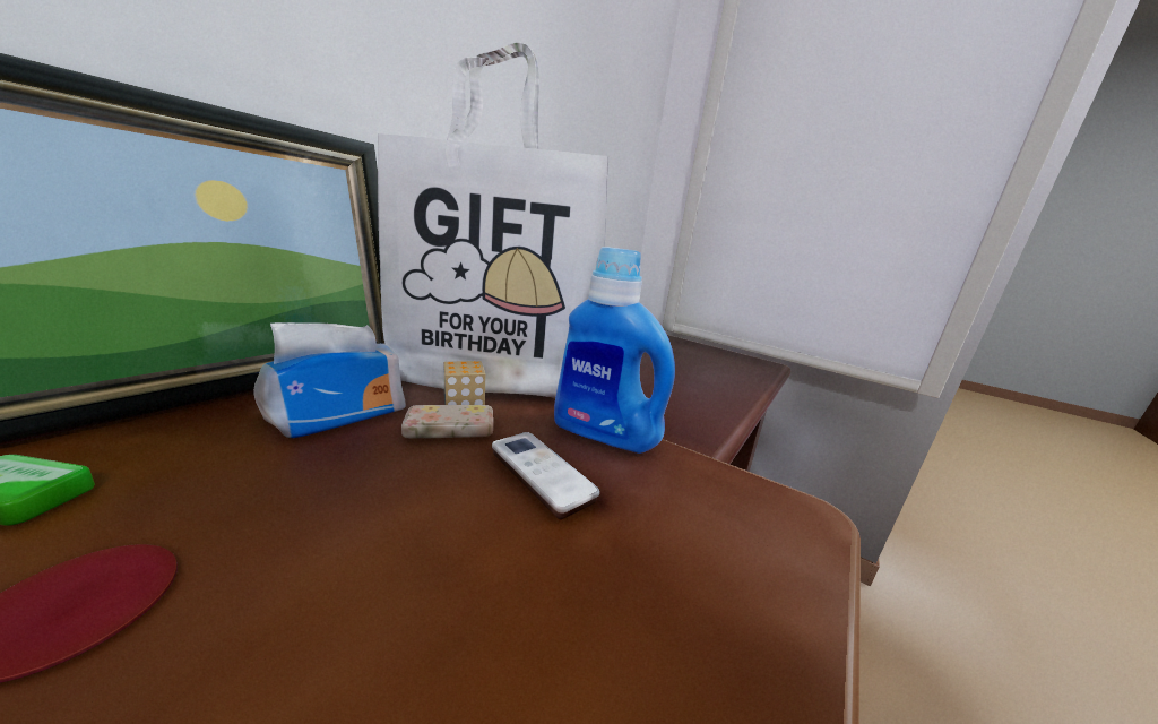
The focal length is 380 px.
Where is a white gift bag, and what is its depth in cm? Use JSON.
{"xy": [503, 301], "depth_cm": 56.5}
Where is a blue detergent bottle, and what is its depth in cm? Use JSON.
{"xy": [616, 393], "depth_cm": 46.4}
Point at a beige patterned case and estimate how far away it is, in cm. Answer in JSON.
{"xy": [431, 423], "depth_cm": 45.9}
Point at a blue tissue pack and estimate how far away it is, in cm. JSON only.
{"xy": [336, 395], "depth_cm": 46.3}
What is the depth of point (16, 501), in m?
0.289
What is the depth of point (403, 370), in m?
0.599
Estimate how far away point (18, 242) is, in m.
0.372
